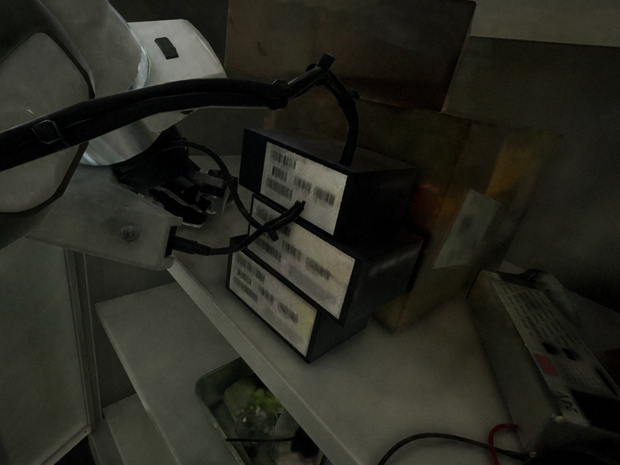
Seen from the camera, the black box located at (296, 155) lies at a depth of 9 inches.
Between point (266, 60) and point (383, 418), the one lying at greater depth is point (266, 60).
The z-distance from the camera to point (284, 348) is 10 inches.
In camera coordinates, point (303, 60) has a depth of 11 inches.
